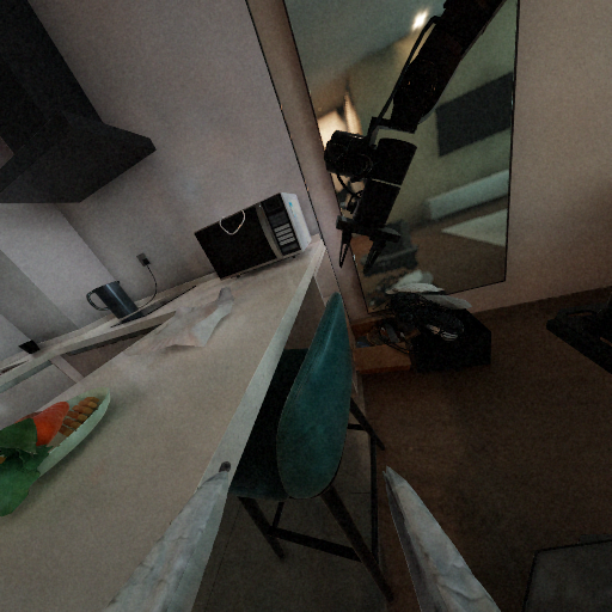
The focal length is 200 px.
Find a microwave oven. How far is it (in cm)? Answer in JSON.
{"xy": [264, 224], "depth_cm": 87.8}
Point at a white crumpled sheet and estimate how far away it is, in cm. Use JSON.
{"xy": [195, 319], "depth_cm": 63.3}
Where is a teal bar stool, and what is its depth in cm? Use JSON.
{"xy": [306, 407], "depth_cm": 28.4}
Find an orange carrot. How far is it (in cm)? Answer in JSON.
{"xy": [23, 450], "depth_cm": 22.9}
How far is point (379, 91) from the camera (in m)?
0.921
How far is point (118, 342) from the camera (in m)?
1.155
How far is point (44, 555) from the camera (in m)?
0.170
